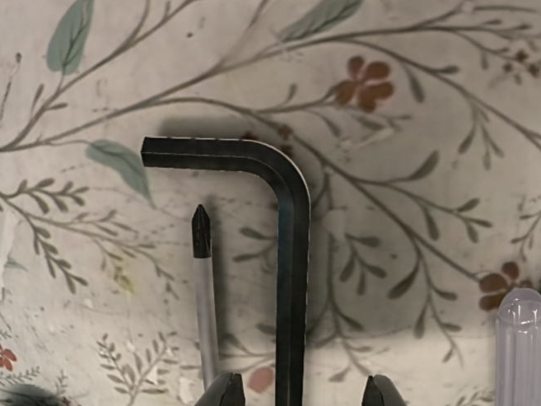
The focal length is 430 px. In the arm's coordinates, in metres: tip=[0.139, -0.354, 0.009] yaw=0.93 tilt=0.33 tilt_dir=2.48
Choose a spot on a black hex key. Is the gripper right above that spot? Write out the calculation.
Black hex key: pixel (287, 242)
Going straight down, the gripper lands at: (306, 337)
Error right in the picture: about -0.005 m
Error up in the picture: about 0.032 m
Picture right, in the arm's axes = (cos(yaw), sin(yaw)) = (cos(0.93), sin(0.93)) = (0.598, 0.802)
Picture up, in the arm's axes = (-sin(yaw), cos(yaw)) = (-0.802, 0.598)
Move = error right * picture right + error up * picture up = -0.005 * (0.598, 0.802) + 0.032 * (-0.802, 0.598) = (-0.029, 0.015) m
Goal = tip + move = (0.139, -0.354) + (-0.029, 0.015) = (0.110, -0.339) m
Length of the move = sqrt((-0.029)^2 + 0.015^2) = 0.033 m
Lined up (within 0.02 m)? 0.033 >= 0.02, so no
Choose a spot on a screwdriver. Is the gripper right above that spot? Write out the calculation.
Screwdriver: pixel (514, 381)
Going straight down, the gripper lands at: (306, 337)
Error right in the picture: about 0.061 m
Error up in the picture: about -0.011 m
Picture right, in the arm's axes = (cos(yaw), sin(yaw)) = (cos(0.93), sin(0.93)) = (0.598, 0.802)
Picture up, in the arm's axes = (-sin(yaw), cos(yaw)) = (-0.802, 0.598)
Move = error right * picture right + error up * picture up = 0.061 * (0.598, 0.802) + (-0.011) * (-0.802, 0.598) = (0.045, 0.042) m
Goal = tip + move = (0.139, -0.354) + (0.045, 0.042) = (0.184, -0.312) m
Length of the move = sqrt(0.045^2 + 0.042^2) = 0.062 m
Lined up (within 0.02 m)? 0.062 >= 0.02, so no
